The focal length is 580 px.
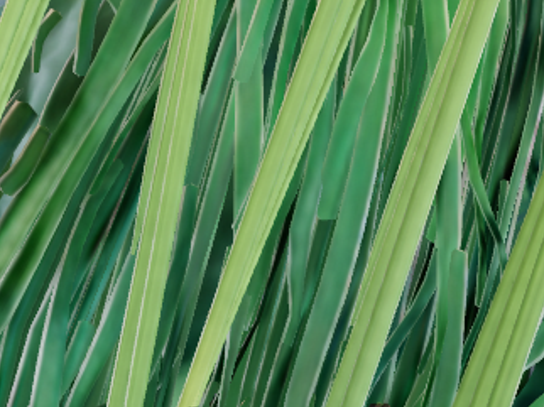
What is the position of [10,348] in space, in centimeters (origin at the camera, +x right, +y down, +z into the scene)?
(-9.4, 5.3, 20.7)

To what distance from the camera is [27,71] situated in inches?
10.92

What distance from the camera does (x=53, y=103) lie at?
0.264 metres

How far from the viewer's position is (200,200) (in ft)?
0.651

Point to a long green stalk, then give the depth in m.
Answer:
(301, 115), 0.153 m

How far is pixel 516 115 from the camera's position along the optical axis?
7.49 inches

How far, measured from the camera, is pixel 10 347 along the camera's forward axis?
20.7cm

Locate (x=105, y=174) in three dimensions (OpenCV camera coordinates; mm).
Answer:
(-52, -7, 189)

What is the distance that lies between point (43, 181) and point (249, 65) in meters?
0.076

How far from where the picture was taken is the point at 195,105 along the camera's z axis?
0.160 meters

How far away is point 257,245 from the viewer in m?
0.155

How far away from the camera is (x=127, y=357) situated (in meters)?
0.161
